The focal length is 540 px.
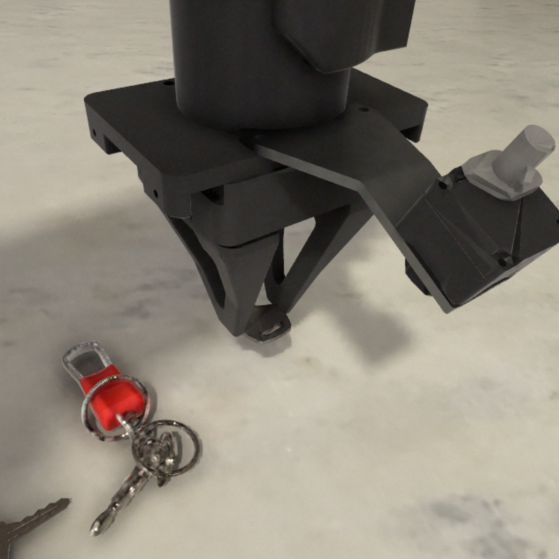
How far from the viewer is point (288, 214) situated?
17.3cm

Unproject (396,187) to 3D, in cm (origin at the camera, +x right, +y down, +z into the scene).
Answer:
(3.0, -2.4, 14.0)

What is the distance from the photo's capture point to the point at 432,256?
0.127 m

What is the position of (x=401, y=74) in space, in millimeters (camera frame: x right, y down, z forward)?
(150, -252, 662)

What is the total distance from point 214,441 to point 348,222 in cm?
11.6

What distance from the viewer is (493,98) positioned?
620mm

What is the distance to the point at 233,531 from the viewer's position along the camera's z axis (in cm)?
20.9

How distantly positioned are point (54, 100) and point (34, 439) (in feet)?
1.283

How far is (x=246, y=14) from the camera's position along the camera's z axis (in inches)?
5.49

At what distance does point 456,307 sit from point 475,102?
1.810ft

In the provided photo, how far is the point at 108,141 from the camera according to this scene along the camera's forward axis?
0.172 metres

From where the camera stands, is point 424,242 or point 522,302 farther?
point 522,302

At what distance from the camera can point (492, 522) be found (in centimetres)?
22.0

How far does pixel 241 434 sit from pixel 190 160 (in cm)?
14.0

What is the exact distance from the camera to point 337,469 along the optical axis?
0.765ft

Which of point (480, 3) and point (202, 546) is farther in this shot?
point (480, 3)

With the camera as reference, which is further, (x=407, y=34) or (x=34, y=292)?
(x=34, y=292)
